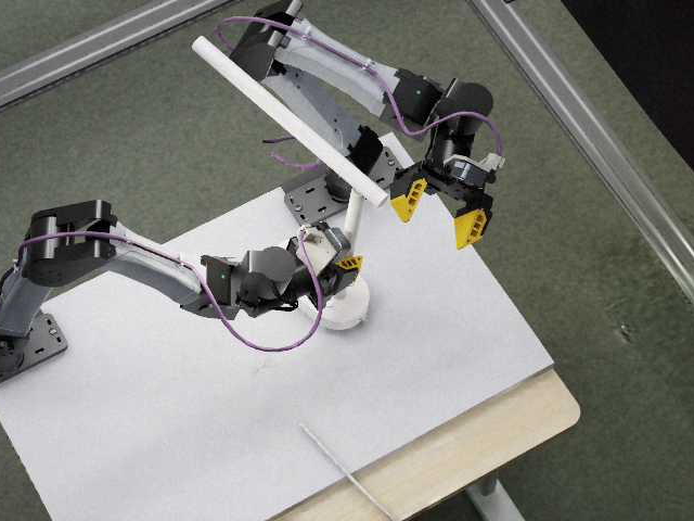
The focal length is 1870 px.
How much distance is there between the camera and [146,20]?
4010mm

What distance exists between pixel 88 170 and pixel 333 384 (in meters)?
1.125

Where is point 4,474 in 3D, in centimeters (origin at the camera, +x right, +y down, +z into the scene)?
(-64.4, 40.3, 353.5)

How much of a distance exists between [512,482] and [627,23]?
88.8 cm

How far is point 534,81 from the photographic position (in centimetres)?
393.6

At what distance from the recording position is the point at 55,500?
2.831 m

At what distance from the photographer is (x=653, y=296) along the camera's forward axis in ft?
12.195

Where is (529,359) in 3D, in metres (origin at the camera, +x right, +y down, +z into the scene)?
(0.287, 0.156, 2.944)

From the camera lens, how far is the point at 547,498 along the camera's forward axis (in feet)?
11.527

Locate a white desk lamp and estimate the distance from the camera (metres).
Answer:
[372, 191], 2.633 metres

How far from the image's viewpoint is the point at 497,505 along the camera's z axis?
3.477 metres

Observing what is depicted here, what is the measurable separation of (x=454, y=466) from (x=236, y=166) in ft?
3.844

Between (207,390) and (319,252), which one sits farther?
(207,390)

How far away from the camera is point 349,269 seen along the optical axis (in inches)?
110.17

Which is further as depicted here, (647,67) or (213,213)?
(213,213)

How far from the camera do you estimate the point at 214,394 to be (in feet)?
9.566

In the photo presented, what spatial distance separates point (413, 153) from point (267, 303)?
47.11 inches

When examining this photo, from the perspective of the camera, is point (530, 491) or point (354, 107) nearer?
point (530, 491)
